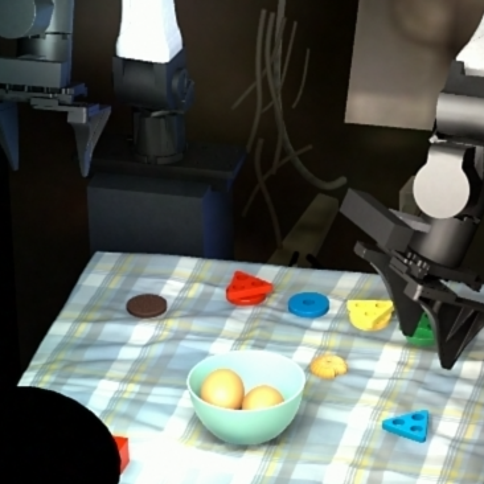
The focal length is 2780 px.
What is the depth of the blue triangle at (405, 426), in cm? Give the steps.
Physical size ≈ 4.6 cm
Edge pixels: (382, 426), (427, 426)
Size in the image = 427 − 382 = 45 px
Distance from the camera = focal length × physical size / size in the image = 2780 × 4.6 / 45 = 284.2 cm
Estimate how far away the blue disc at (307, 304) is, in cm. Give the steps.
Physical size ≈ 4.4 cm
Edge pixels: (288, 304), (329, 304)
Size in the image = 329 − 288 = 41 px
Distance from the camera = focal length × physical size / size in the image = 2780 × 4.4 / 41 = 298.3 cm
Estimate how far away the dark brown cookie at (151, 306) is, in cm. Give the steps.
Physical size ≈ 4.4 cm
Edge pixels: (125, 306), (166, 306)
Size in the image = 166 − 125 = 41 px
Distance from the camera = focal length × physical size / size in the image = 2780 × 4.4 / 41 = 298.3 cm
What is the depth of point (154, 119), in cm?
326.1
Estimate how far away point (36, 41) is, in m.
2.894
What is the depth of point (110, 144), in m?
3.324
